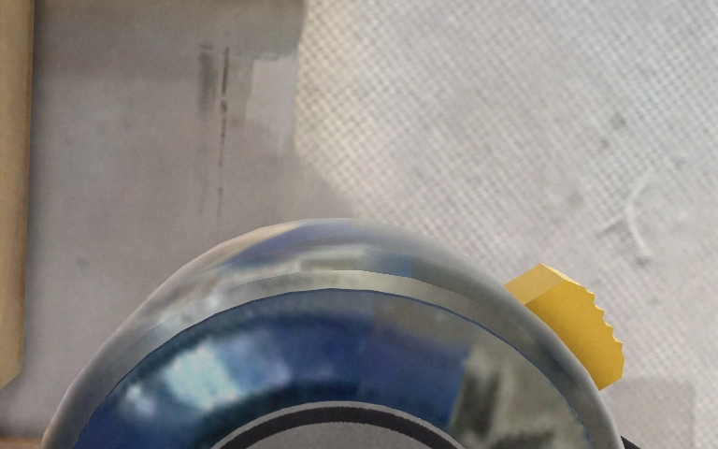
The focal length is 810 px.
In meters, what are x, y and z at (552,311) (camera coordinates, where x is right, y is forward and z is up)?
(0.023, 0.096, -0.010)

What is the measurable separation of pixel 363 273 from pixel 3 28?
9.2 centimetres

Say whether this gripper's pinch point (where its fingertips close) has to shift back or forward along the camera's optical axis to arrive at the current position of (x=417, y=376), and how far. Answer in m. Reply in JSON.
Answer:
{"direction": "back", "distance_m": 0.029}

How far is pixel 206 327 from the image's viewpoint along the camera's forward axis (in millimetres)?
82

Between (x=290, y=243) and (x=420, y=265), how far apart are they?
15mm

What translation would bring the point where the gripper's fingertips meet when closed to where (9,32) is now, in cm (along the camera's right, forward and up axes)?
(-5.8, 3.1, 6.9)

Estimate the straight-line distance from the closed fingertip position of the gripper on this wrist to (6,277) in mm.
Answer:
78

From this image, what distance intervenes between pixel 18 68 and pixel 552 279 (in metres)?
0.105

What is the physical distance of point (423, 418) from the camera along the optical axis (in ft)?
0.275

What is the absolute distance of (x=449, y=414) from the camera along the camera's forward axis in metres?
0.084

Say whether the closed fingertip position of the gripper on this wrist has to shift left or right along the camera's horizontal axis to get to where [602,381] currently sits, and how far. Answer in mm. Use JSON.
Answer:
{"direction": "right", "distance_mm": 33}

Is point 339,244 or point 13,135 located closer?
point 339,244

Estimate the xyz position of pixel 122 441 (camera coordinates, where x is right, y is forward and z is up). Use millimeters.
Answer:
(-24, 83, -22)

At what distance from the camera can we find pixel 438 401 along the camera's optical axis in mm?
84

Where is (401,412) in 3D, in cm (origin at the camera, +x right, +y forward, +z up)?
(0.4, 8.3, -1.9)

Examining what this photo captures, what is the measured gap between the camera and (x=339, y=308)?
0.083m

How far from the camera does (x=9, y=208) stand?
14.9cm

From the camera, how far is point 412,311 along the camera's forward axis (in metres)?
0.083

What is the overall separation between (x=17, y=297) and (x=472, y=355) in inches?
4.22

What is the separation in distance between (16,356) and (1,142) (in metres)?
0.044

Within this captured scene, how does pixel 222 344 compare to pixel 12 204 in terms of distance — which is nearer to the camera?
pixel 222 344

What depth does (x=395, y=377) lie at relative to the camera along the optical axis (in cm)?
8.3

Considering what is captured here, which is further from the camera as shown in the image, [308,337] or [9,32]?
[9,32]

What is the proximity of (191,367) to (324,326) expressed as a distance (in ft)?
0.046

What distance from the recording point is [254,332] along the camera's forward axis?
0.269ft
